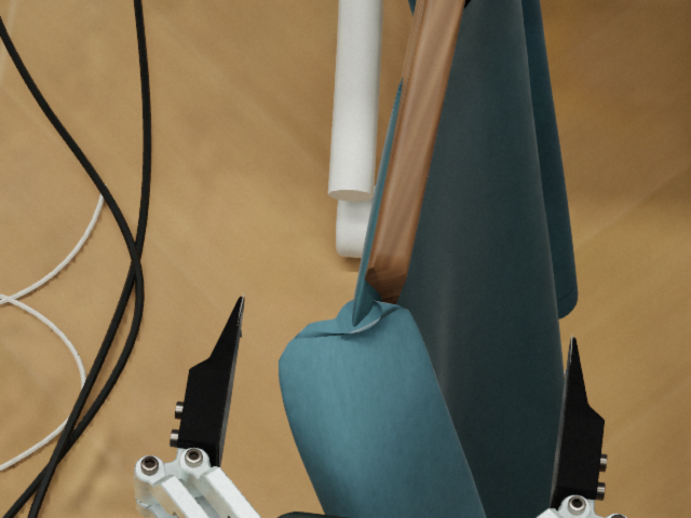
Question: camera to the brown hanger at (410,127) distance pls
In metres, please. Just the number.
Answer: 0.81

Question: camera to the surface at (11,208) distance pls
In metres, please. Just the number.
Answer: 2.06

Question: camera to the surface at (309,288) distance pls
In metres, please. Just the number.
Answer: 2.02

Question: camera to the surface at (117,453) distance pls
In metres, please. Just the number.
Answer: 1.94

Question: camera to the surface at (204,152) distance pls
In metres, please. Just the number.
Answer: 2.09

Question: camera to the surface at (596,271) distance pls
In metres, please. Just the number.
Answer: 2.02

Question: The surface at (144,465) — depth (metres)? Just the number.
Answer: 0.78

